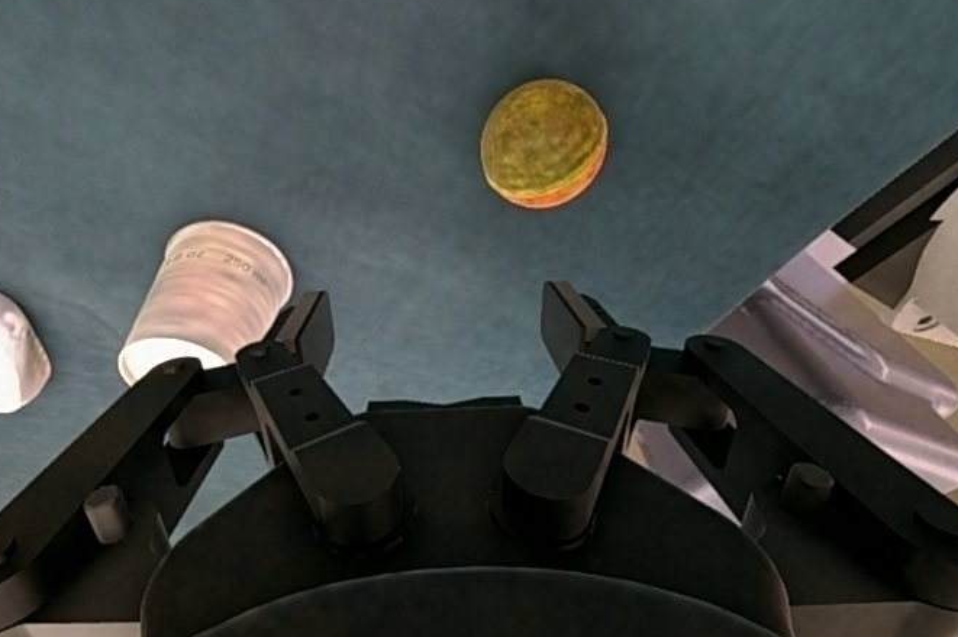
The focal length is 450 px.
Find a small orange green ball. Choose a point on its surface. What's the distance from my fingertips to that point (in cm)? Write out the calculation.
Where the fingertips would meet: pixel (436, 310), depth ≈ 15.6 cm
Small orange green ball: pixel (544, 148), depth ≈ 17.5 cm
Ahead = object depth − fingertip depth = 17.5 − 15.6 = 1.9 cm
Right of the fingertips ≈ 4.3 cm
Down from the fingertips ≈ -6.3 cm
Distance = √(ahead² + right² + down²) = √(1.9² + 4.3² + (-6.3)²) = 7.9 cm
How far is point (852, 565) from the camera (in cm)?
6.2
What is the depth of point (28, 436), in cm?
39.3
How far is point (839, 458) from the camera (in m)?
0.070
